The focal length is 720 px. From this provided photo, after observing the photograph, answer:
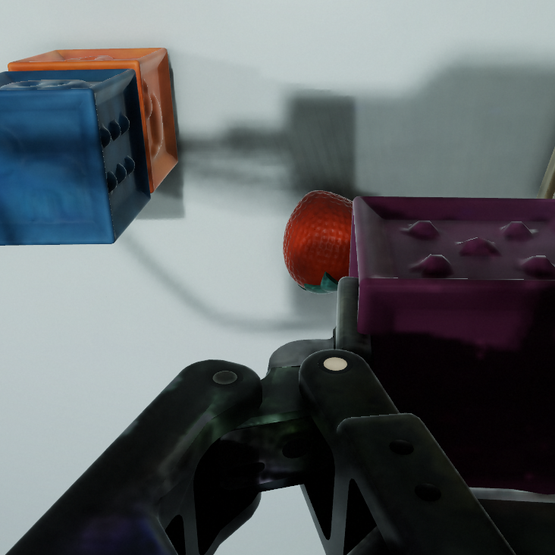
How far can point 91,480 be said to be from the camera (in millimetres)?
95

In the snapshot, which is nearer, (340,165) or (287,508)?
(340,165)

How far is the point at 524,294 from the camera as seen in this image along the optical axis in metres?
0.132

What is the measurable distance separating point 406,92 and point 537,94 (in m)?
0.060

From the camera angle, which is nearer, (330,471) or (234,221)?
(330,471)

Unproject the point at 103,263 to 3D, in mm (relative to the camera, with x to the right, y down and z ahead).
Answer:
(-91, -7, 384)

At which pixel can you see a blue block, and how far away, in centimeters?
(79, 128), 25.1 centimeters

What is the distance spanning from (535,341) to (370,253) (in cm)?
3.7

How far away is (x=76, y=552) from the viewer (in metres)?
0.083

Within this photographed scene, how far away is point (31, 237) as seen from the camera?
10.37 inches

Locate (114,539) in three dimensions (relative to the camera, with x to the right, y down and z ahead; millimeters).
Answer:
(-19, 31, 85)

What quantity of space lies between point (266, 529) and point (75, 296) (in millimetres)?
185

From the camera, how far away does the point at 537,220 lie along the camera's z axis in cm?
17.1

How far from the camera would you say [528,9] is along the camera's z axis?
319 millimetres

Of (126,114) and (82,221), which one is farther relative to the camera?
(126,114)

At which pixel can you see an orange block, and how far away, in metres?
(148, 85), 0.318 metres

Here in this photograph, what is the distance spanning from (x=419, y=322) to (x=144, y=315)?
273 millimetres

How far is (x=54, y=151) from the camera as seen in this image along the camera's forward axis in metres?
0.254

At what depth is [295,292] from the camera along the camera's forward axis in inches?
14.98
